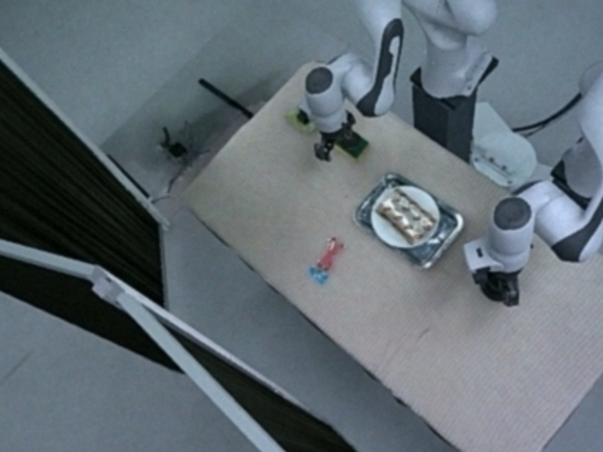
<question>I need to know: is the folding screen at column 26, row 179 over 3 metres from the camera?</question>
<answer>No.</answer>
<question>depth of the metal tray at column 447, row 228</question>
<answer>1.76 metres.</answer>
<question>Along the viewing direction, how far away is the candy packet at column 320, row 275?</question>
<answer>1.78 metres.</answer>
<question>Estimate how far the candy packet at column 320, row 275 lies from the folding screen at column 26, row 179 in the physical scene.</question>
<answer>0.81 metres.</answer>
<question>How far is the gold packet at column 400, row 208 from me, looking through this camera?</question>
<answer>1.77 metres.</answer>
<question>How long would a straight line from the gold packet at column 400, row 208 to point column 379, row 130 be?</question>
<answer>0.28 metres.</answer>
<question>Can you tell me which is farther away, point column 532, row 259 or point column 177, row 354?</question>
<answer>Point column 532, row 259.</answer>
